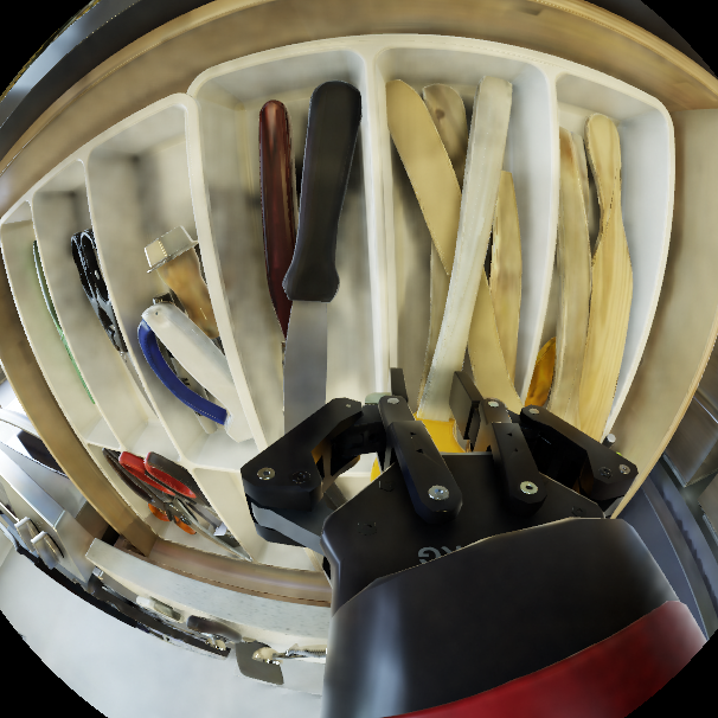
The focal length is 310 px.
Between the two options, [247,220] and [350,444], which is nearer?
[350,444]

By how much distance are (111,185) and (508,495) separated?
0.274m

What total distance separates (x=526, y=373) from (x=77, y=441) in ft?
1.599

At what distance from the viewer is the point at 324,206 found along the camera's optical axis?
0.149 metres

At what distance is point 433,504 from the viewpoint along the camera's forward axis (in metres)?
0.066

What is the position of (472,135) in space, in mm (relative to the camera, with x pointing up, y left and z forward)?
(115, -58, 122)

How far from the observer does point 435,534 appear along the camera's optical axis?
0.211 ft

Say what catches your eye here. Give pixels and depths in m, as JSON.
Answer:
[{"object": "yellow spatula", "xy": [450, 356], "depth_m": 0.162}, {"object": "black handled utensil", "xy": [312, 290], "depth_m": 0.169}]

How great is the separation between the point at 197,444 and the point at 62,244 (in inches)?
9.04

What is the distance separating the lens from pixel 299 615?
23.5 cm

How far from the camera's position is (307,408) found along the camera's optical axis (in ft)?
0.667

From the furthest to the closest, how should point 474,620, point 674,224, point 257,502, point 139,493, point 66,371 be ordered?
1. point 139,493
2. point 66,371
3. point 674,224
4. point 257,502
5. point 474,620

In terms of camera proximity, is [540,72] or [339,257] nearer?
[540,72]

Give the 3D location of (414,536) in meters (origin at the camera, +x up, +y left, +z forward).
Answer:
(-0.042, -0.013, 0.064)

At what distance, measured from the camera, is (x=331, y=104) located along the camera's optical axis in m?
0.123

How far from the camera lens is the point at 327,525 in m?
0.068

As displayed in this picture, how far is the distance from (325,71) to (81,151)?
168 mm

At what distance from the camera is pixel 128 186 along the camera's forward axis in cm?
15.6
